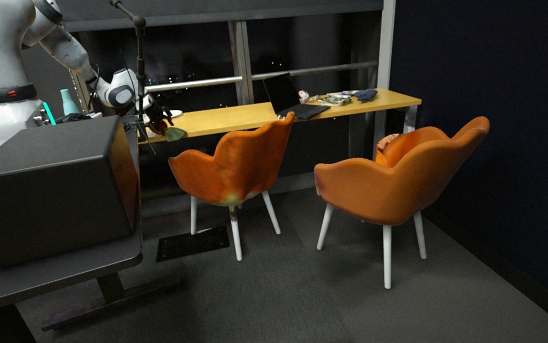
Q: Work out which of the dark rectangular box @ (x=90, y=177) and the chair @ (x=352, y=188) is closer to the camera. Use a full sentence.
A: Of the dark rectangular box @ (x=90, y=177) and the chair @ (x=352, y=188), the lower depth value goes to the dark rectangular box.
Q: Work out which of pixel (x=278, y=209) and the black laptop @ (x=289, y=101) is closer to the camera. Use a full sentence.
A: Of pixel (x=278, y=209) and the black laptop @ (x=289, y=101), the lower depth value goes to the black laptop @ (x=289, y=101).
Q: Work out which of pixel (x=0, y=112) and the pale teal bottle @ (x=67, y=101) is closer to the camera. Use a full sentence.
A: Of pixel (x=0, y=112) and the pale teal bottle @ (x=67, y=101), the lower depth value goes to pixel (x=0, y=112).
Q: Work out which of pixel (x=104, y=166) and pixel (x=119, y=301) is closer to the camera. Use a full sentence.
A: Of pixel (x=104, y=166) and pixel (x=119, y=301), the lower depth value goes to pixel (x=104, y=166).
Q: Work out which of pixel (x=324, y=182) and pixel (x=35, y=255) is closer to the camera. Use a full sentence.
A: Of pixel (x=324, y=182) and pixel (x=35, y=255), the lower depth value goes to pixel (x=35, y=255).
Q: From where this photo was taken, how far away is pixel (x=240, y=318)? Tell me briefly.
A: From the lens, pixel (x=240, y=318) is about 1.44 m away.
